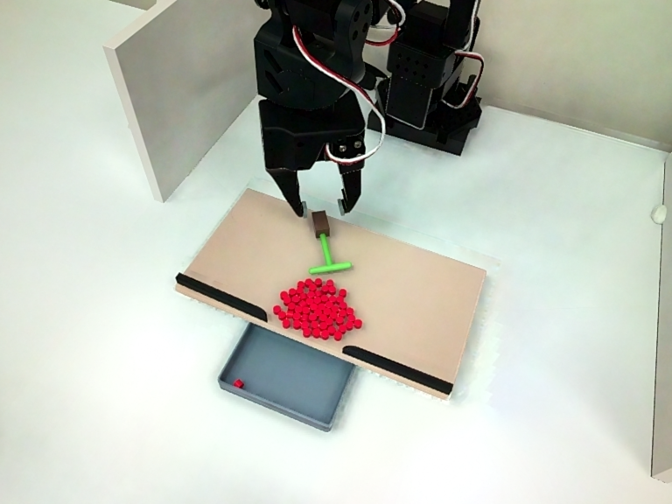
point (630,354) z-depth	38.2 centimetres
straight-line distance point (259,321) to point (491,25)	39.1 centimetres
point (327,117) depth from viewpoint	31.7 centimetres
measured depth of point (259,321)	36.4 centimetres
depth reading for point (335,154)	32.6 centimetres
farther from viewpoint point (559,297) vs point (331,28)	Point (559,297)
